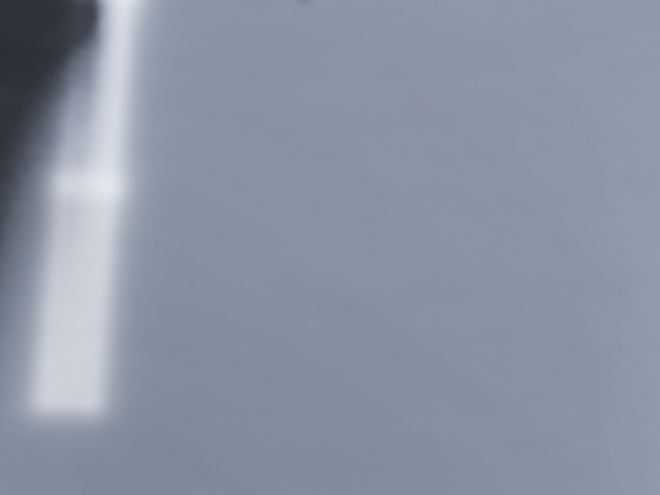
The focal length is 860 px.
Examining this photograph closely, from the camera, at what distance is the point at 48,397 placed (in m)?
0.077

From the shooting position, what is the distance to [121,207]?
0.080m

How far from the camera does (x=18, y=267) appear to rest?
3.13 inches

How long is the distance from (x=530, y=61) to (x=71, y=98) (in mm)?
44

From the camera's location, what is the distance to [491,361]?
0.250 feet

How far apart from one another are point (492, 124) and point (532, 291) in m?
0.016

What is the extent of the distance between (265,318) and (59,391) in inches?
0.78

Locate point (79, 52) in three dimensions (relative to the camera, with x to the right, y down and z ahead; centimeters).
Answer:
(-2.4, -1.9, 8.3)

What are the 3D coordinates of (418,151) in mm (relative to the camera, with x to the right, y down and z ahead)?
(8, -9, 80)

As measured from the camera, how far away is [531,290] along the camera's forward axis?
77 millimetres

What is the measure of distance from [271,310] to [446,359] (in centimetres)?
1.6

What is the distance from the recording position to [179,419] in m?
0.076

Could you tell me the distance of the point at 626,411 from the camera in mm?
75

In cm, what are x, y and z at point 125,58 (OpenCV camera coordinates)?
(-2.0, -1.8, 8.3)

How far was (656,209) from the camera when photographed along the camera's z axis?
0.078 m

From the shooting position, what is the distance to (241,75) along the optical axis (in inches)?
3.24

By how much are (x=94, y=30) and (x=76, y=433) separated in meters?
0.038
